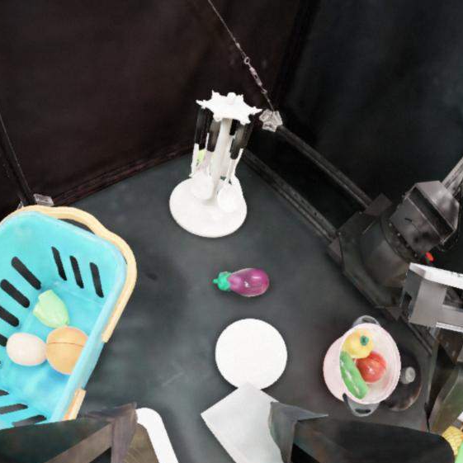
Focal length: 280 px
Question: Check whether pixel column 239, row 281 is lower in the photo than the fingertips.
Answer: No.

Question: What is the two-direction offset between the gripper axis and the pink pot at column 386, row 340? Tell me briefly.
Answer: You'd move 26.9 cm right and 8.3 cm down.

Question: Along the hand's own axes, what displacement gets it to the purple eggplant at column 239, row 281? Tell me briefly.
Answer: Head 4.6 cm right, 0.9 cm up and 27.4 cm forward.

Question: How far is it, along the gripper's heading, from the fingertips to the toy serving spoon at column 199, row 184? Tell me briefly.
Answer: Around 31.2 cm to go.

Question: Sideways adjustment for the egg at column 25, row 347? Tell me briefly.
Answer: I'd say 22.0 cm left.

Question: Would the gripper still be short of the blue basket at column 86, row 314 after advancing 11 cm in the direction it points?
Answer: Yes

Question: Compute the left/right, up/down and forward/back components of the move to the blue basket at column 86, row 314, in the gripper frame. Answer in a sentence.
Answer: Move the gripper 16.6 cm left, 3.7 cm down and 24.4 cm forward.

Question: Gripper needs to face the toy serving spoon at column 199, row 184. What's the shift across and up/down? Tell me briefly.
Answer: Approximately 1.1 cm left and 14.9 cm up.

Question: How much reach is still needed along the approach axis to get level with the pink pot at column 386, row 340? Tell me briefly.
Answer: Around 22.9 cm forward.

